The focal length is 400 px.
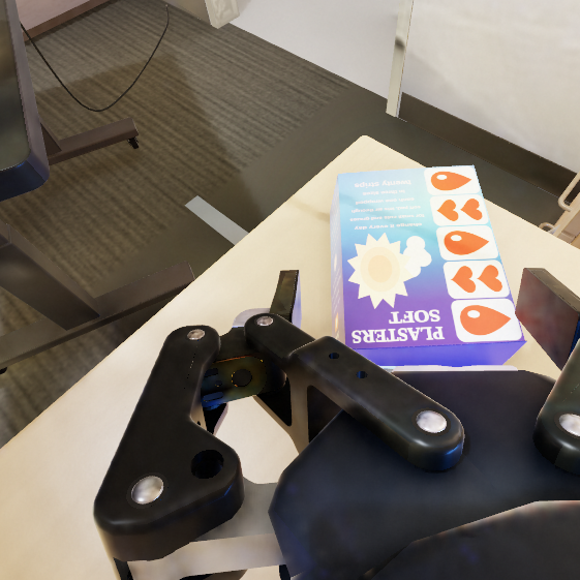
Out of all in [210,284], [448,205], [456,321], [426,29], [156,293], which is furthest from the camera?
[426,29]

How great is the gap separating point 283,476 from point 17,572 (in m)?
0.167

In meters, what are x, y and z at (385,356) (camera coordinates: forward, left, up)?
(0.176, -0.043, -0.029)

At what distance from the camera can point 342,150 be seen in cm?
130.8

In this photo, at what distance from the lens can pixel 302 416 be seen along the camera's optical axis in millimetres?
101

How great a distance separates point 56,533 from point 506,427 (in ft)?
0.617

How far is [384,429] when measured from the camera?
7.4cm

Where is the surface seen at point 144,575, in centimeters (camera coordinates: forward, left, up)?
(7.1, 2.4, -4.8)

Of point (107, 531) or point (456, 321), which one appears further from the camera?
point (456, 321)

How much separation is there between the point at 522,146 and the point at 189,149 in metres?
1.053

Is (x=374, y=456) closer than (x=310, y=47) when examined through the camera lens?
Yes

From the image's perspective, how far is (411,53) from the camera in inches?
45.25

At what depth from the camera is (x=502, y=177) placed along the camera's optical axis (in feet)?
3.896

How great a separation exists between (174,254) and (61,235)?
0.366m

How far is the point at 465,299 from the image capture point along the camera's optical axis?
0.172 metres

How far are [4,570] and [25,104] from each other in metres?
0.250

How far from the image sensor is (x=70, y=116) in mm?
1523

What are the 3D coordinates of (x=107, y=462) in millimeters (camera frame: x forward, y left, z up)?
(191, 82, -77)

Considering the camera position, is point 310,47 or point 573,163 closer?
point 573,163

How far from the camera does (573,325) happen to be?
117 millimetres

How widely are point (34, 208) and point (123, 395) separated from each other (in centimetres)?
135.4

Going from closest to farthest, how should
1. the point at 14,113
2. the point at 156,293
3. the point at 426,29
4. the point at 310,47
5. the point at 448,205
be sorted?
the point at 448,205, the point at 14,113, the point at 156,293, the point at 426,29, the point at 310,47

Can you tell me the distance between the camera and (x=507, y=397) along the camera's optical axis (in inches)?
3.36
